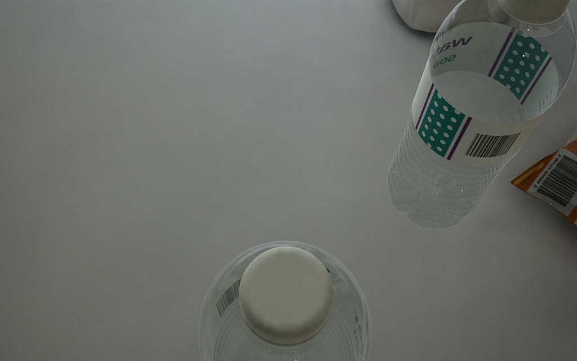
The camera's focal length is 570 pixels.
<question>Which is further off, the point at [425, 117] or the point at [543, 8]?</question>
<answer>the point at [425, 117]</answer>
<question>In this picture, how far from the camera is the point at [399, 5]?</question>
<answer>roughly 46.1 cm</answer>
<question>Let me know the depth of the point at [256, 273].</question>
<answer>roughly 16.8 cm</answer>
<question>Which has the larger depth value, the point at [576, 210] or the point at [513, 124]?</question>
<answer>the point at [576, 210]</answer>
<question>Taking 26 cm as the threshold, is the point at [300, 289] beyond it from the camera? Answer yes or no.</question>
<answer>no</answer>
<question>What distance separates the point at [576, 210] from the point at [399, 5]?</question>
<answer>roughly 20.8 cm</answer>
